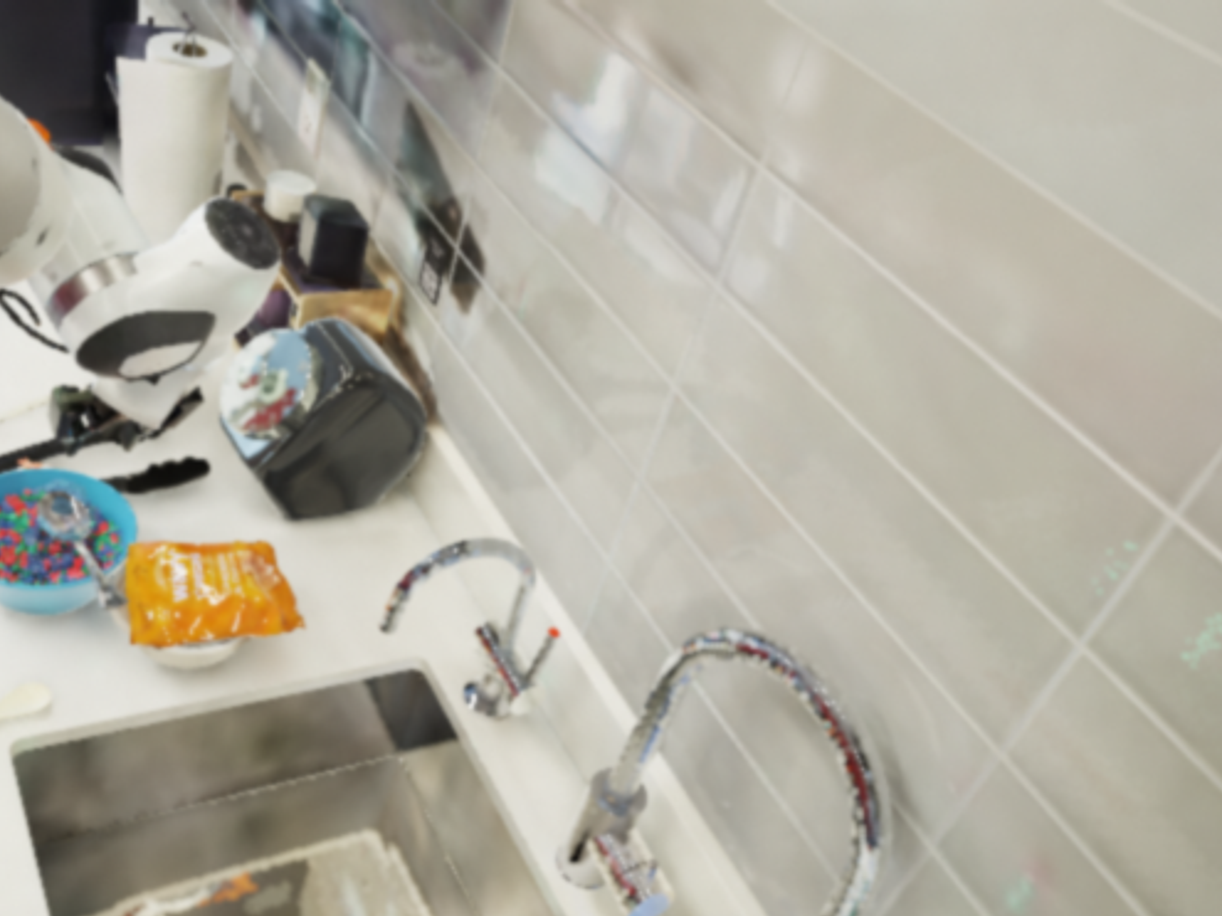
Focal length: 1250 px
Prompt: What would a ruler say the orange packet at x=233, y=576 is, lengthwise?
A) 0.34 m B) 0.16 m
Response: B) 0.16 m

Prompt: Tell me how far into the scene the large faucet at x=603, y=828 sits, measured from the camera.
A) 2.20 m B) 1.09 m
Response: B) 1.09 m

